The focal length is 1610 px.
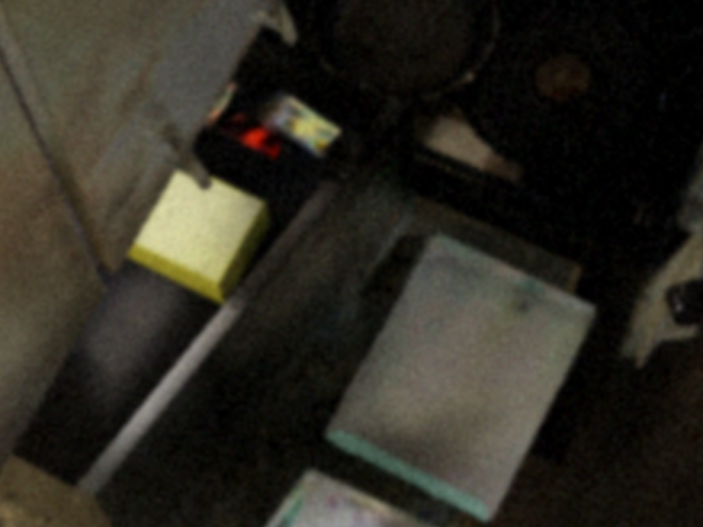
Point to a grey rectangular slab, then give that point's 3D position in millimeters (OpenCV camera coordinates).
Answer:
(476, 425), at (135, 176, 1768)

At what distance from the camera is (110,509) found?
4.981 feet

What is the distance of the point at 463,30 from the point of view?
1881mm

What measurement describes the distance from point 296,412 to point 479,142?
371 mm

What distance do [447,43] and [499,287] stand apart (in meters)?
0.290

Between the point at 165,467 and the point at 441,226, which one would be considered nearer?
the point at 165,467

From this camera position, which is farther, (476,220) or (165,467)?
(476,220)

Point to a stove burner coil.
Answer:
(560,65)

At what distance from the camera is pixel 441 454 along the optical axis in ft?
5.763

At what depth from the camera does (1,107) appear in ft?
3.019

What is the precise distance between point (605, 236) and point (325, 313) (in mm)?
319

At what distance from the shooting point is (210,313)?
1.525 meters

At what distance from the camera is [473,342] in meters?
1.805

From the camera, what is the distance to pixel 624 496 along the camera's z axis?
8.576ft

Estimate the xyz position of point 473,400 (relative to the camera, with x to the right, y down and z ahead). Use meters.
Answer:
(0.133, 0.149, 1.779)

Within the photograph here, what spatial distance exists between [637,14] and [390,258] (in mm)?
409

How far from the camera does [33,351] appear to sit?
44.64 inches

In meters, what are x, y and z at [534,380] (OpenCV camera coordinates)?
(0.200, 0.128, 1.786)
